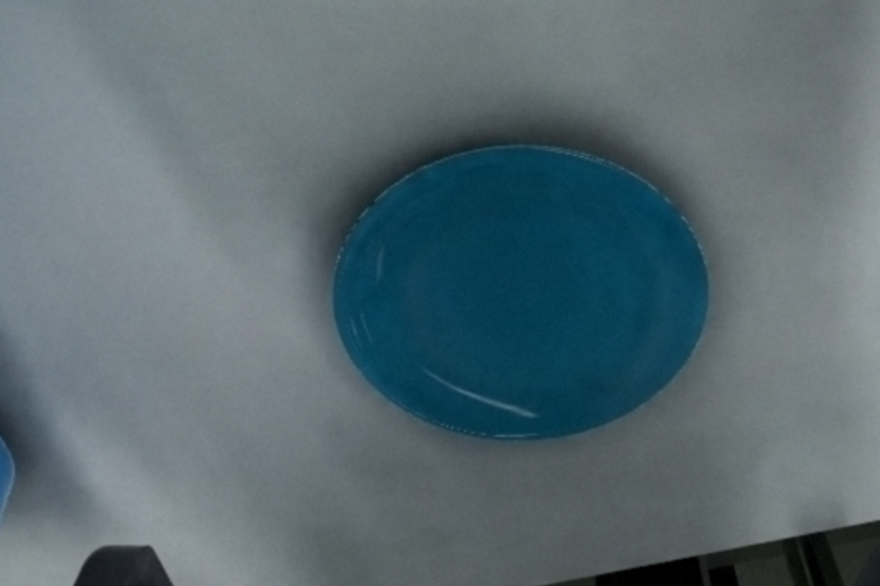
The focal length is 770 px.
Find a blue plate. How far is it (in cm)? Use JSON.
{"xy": [452, 289], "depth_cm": 20.5}
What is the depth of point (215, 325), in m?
0.22
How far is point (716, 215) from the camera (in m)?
0.20
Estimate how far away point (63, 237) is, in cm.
19.8
